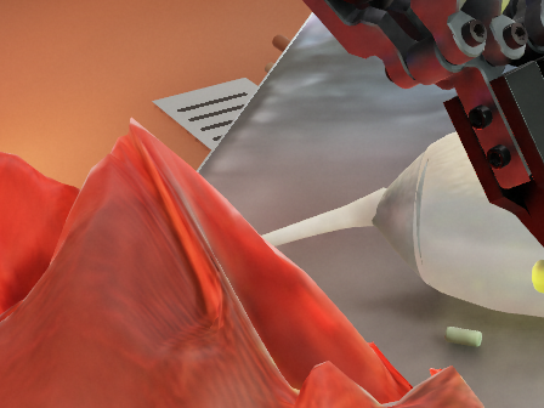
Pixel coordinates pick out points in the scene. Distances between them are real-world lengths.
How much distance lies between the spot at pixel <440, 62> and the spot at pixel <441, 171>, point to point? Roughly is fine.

Around 17 cm.

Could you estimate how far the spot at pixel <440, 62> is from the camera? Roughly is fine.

Around 35 cm.

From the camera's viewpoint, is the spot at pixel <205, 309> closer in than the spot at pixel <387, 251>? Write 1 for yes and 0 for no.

1

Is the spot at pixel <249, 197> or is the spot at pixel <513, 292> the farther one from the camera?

The spot at pixel <249, 197>.

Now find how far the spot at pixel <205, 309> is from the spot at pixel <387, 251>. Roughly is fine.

Around 24 cm.

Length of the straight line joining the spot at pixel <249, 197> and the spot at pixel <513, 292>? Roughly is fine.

Around 17 cm.

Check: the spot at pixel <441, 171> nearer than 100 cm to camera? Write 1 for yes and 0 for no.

1

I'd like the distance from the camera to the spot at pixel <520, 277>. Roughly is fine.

Around 50 cm.

